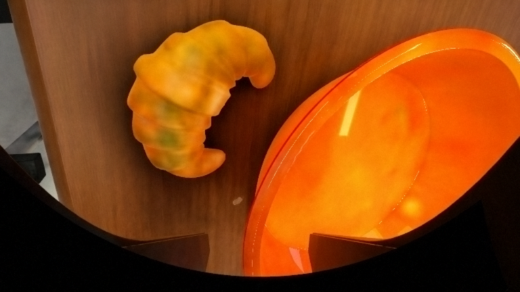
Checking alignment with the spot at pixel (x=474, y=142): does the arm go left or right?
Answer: In the photo, the spot at pixel (x=474, y=142) is found to the right of the gripper.
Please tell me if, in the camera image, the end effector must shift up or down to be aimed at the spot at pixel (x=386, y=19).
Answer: Aiming the end effector at the spot at pixel (x=386, y=19) requires, in the camera image, a move up.
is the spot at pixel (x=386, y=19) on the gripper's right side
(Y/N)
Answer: Y
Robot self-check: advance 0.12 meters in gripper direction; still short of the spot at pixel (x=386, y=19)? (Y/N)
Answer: N
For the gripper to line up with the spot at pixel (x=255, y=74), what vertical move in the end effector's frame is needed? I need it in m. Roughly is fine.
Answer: In the gripper's own frame, the spot at pixel (x=255, y=74)'s up/down displacement from the approach line is 0.07 meters up.
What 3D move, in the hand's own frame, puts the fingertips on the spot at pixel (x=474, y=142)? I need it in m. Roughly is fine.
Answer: The hand-frame displacement from the fingertips to the spot at pixel (x=474, y=142) is 0.13 meters right, 0.03 meters up and 0.05 meters forward.
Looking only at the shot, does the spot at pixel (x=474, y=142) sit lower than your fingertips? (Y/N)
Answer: N.
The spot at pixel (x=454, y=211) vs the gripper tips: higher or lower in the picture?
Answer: In the picture, the spot at pixel (x=454, y=211) appears higher than the gripper tips.
